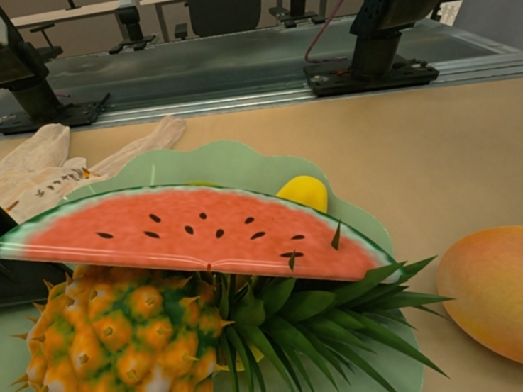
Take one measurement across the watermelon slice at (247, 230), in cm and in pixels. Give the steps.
Physical size ≈ 14.5 cm
Edges: (32, 217), (371, 239)
Size in pixels = √((371 − 32)² + (239 − 217)²) = 340 px
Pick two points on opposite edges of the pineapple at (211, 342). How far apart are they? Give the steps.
Physical size ≈ 14.8 cm
Edges: (27, 344), (405, 341)
Size in pixels = √((405 − 27)² + (344 − 341)²) = 378 px
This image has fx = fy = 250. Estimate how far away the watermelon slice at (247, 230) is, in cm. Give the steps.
Distance = focal length × physical size / size in pixels = 250 × 14.5 / 340 = 10.7 cm
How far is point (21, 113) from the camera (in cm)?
51.4
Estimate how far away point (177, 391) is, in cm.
9.5
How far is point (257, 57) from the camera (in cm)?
62.6
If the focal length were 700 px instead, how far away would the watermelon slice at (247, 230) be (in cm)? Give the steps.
Distance = focal length × physical size / size in pixels = 700 × 14.5 / 340 = 29.9 cm
